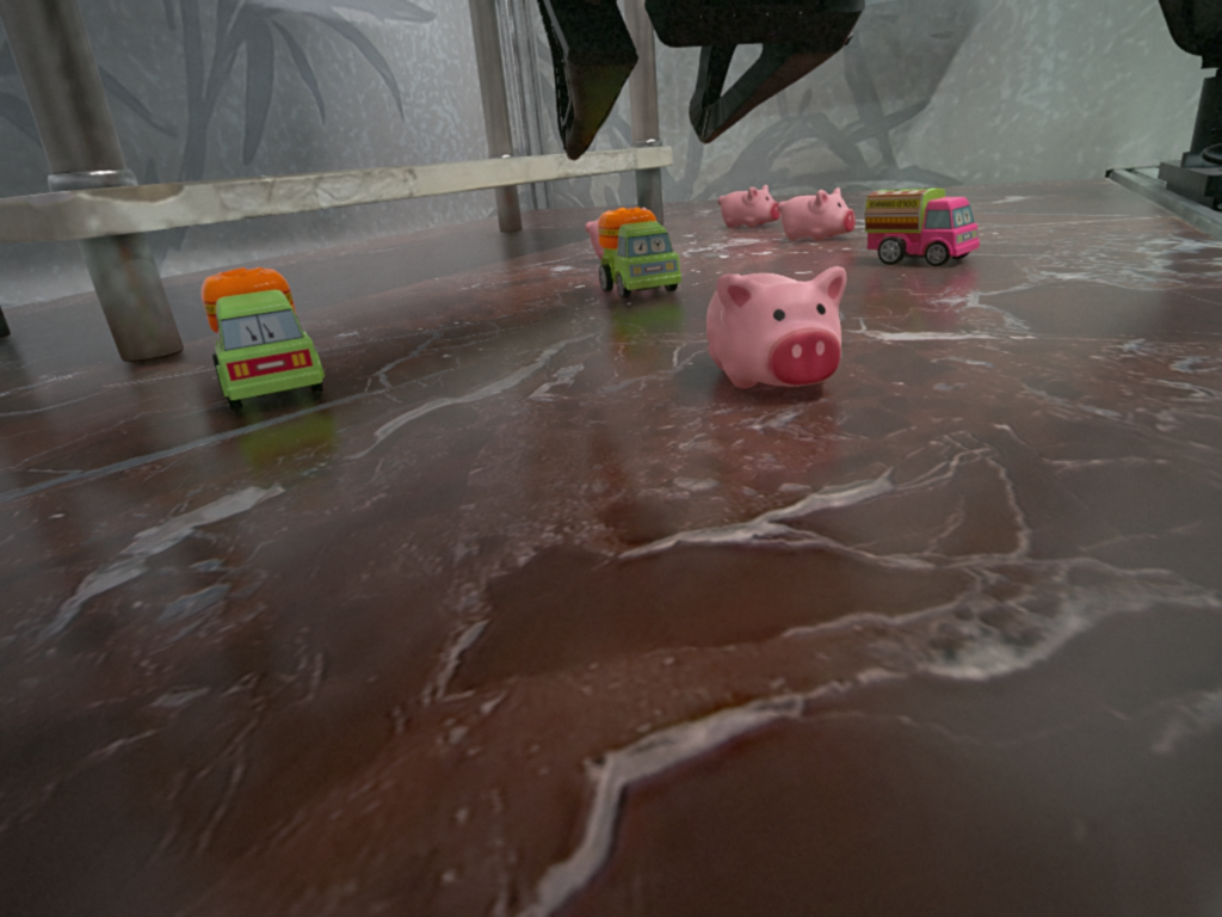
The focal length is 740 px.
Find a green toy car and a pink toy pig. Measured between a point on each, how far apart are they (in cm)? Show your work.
Green toy car: pixel (634, 232), depth ≈ 32.9 cm
Pink toy pig: pixel (831, 214), depth ≈ 46.2 cm
Gap in the image plane ≈ 13.8 cm
Depth gap = 46.2 - 32.9 = 13.3 cm
Distance = sqrt(gap in the image plane^2 + depth gap^2) = sqrt(13.8^2 + 13.3^2) = 19.2 cm
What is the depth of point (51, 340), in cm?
37.1
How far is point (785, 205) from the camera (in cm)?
48.0
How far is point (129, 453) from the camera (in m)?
0.194
